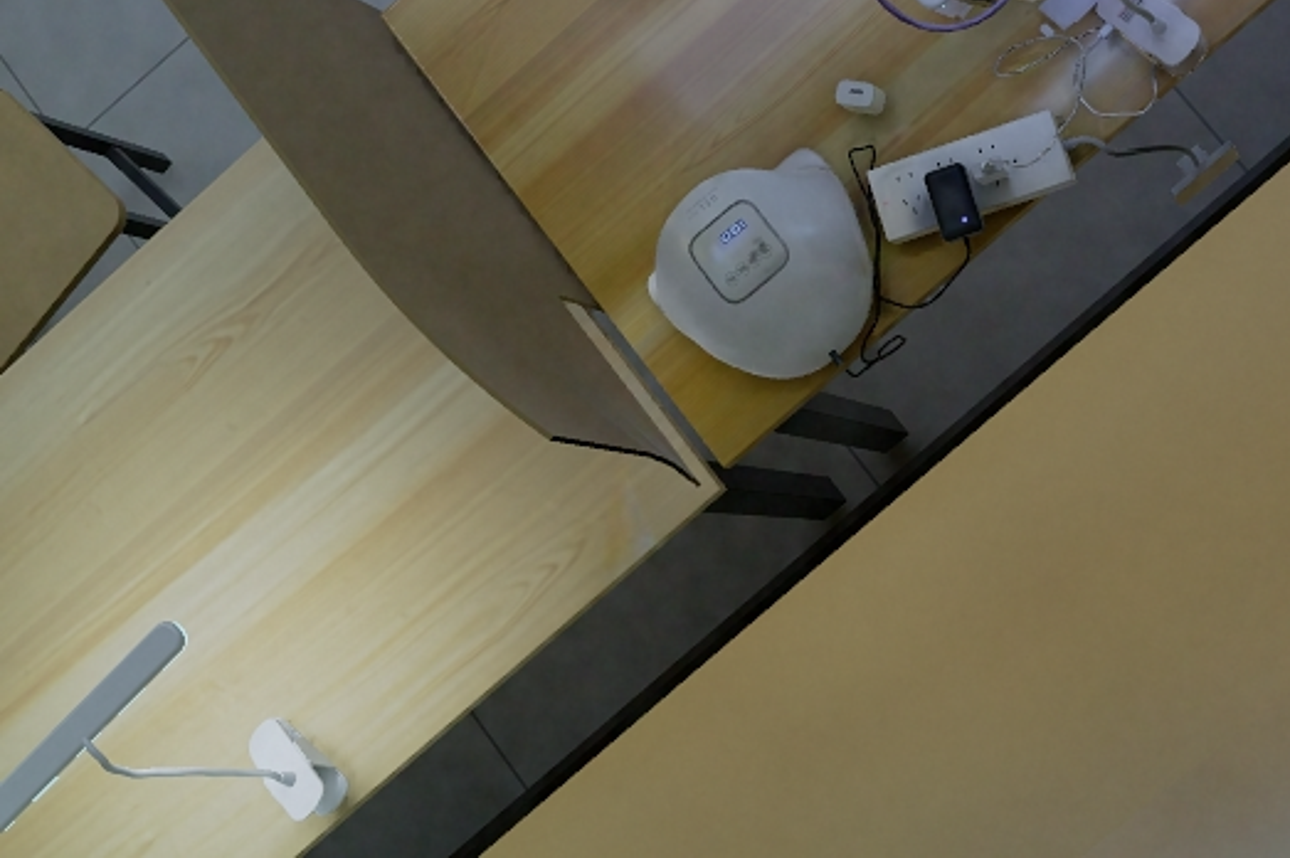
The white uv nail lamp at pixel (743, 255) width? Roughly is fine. around 21 cm
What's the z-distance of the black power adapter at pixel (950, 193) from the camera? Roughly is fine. around 251 cm
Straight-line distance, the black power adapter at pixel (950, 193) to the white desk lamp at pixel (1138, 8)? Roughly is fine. around 25 cm
